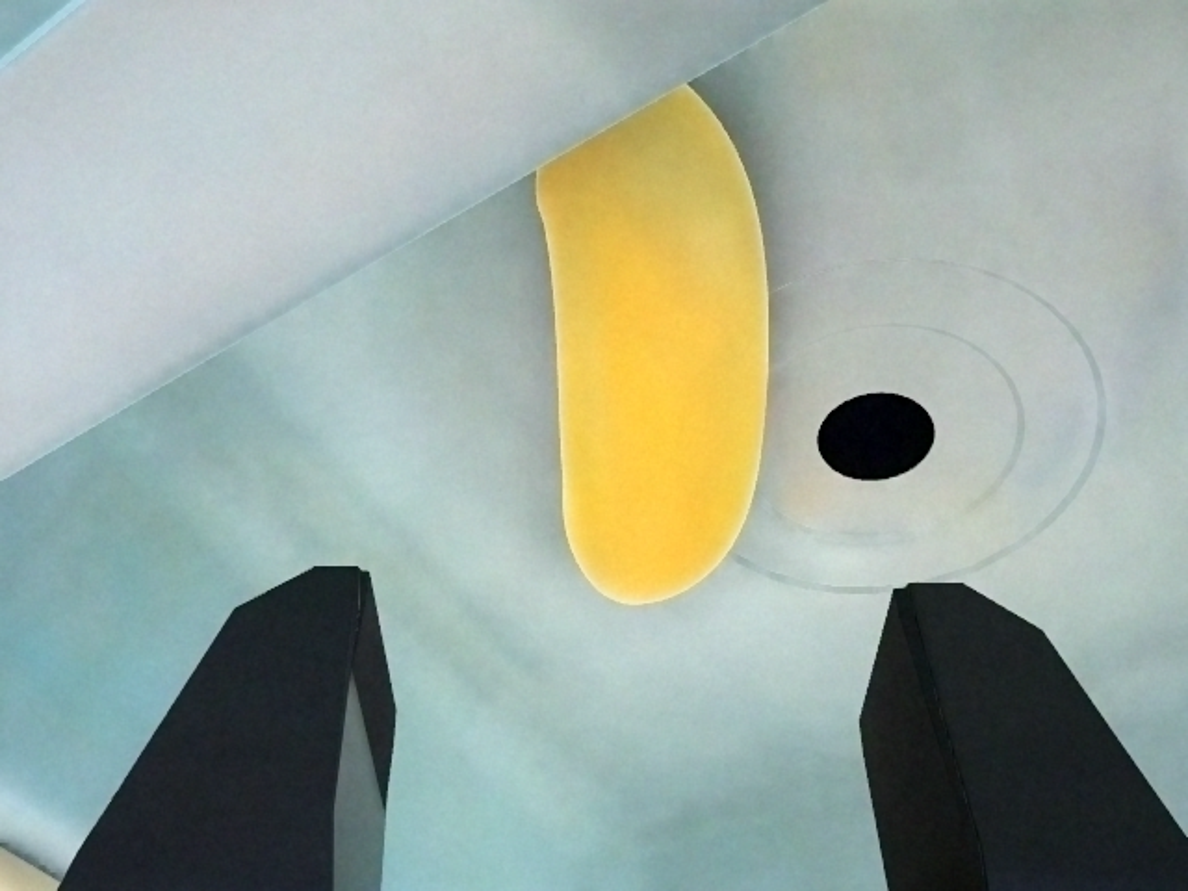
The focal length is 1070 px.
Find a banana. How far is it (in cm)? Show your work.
Position in the image: (667, 288)
Endpoints: (557, 353), (768, 335)
Size in the image = sqrt((768 - 557)^2 + (353 - 335)^2) = 212 px
True size ≈ 2.5 cm
Distance = focal length * true size / size in the image = 1070 * 2.5 / 212 = 12.6 cm
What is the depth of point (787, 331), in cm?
15.5
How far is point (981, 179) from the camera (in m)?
0.14
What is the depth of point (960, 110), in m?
0.13
